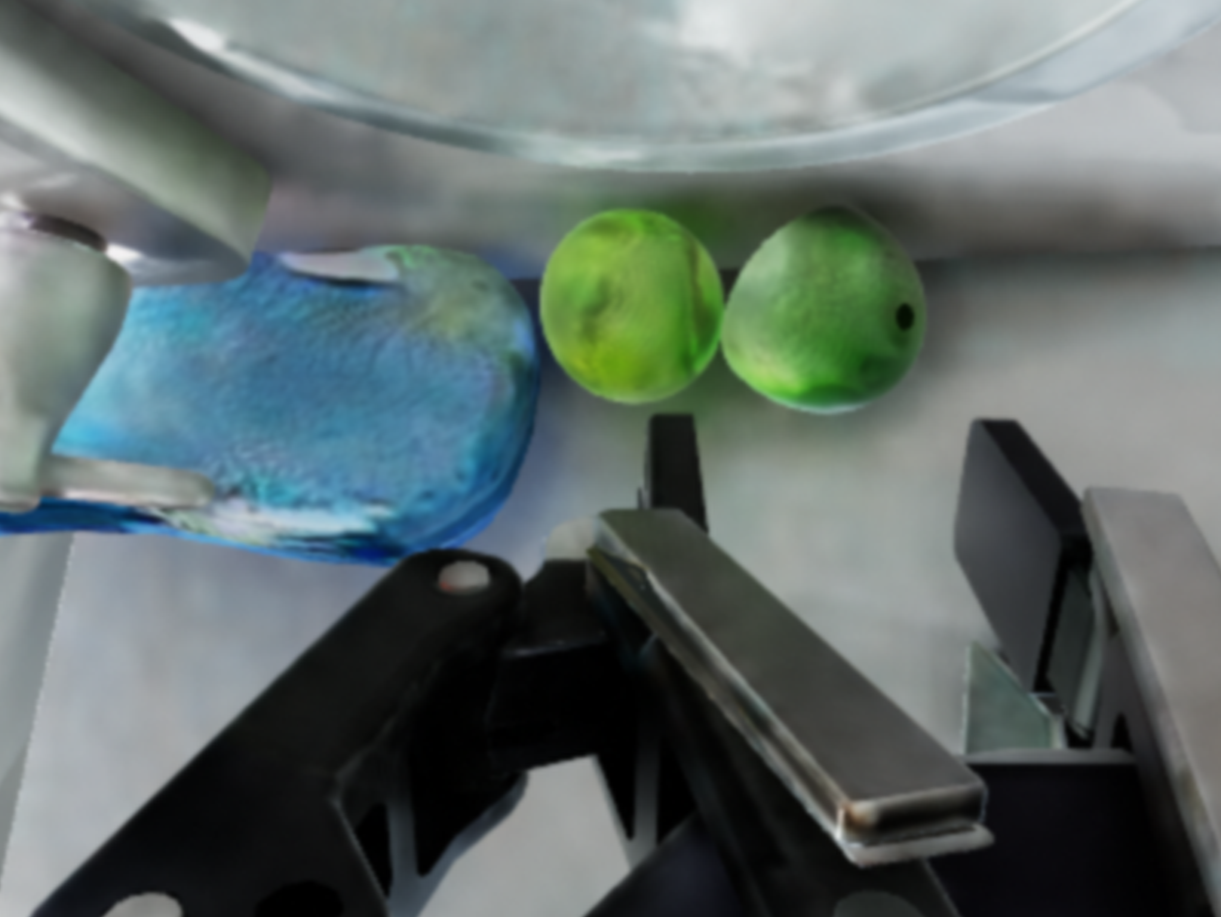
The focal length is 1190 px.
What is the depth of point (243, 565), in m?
0.264
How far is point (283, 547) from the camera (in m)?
0.219
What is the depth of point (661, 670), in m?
0.098
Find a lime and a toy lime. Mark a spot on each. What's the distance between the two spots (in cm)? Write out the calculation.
Lime: pixel (842, 335), depth ≈ 18.5 cm
Toy lime: pixel (664, 326), depth ≈ 19.5 cm
Offset across the image ≈ 2.8 cm
Depth offset = 19.5 - 18.5 = 1.0 cm
Straight-line distance = sqrt(offset across the image^2 + depth offset^2) = sqrt(2.8^2 + 1.0^2) = 3.0 cm
